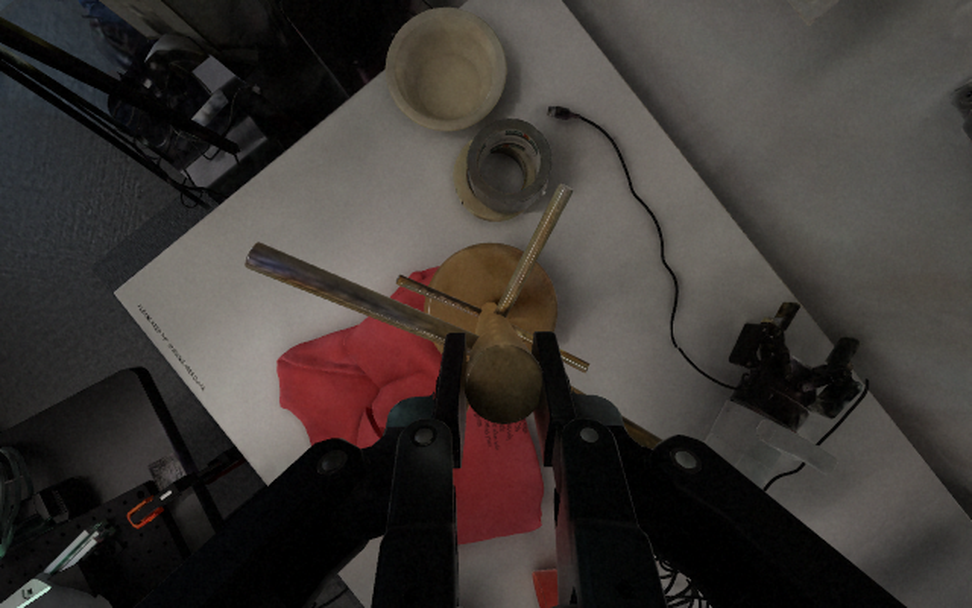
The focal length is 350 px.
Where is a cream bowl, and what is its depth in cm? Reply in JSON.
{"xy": [450, 91], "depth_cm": 49.7}
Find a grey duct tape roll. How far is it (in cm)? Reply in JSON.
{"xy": [526, 133], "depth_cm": 42.5}
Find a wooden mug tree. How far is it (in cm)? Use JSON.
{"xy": [485, 294], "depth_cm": 43.1}
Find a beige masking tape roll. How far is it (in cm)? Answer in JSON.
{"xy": [470, 202], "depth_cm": 47.7}
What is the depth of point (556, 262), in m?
0.500
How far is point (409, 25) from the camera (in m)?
0.459
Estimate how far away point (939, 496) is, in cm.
49.7
